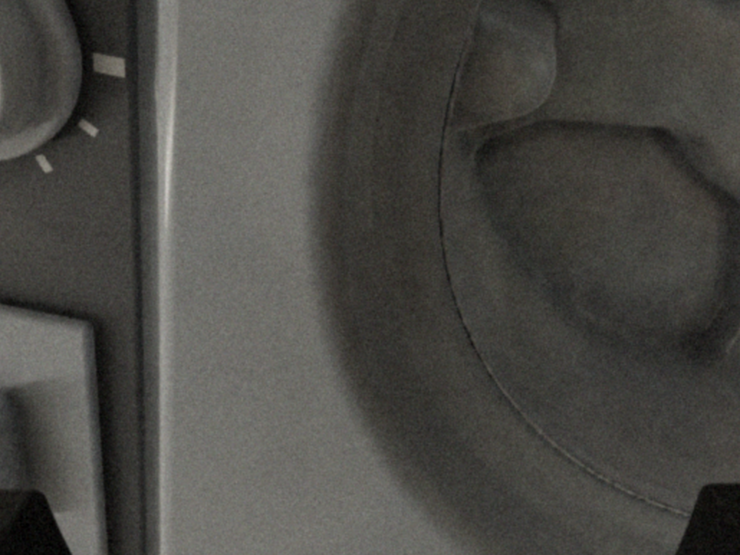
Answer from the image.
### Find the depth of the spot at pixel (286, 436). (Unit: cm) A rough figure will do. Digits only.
17

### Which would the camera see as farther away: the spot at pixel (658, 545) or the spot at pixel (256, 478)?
spot at pixel (658, 545)

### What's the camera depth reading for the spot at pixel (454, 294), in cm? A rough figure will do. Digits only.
18

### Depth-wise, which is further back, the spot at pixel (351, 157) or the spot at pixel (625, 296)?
spot at pixel (625, 296)

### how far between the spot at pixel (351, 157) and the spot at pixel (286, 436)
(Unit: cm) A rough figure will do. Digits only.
7

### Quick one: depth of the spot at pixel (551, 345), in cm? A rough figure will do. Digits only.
25

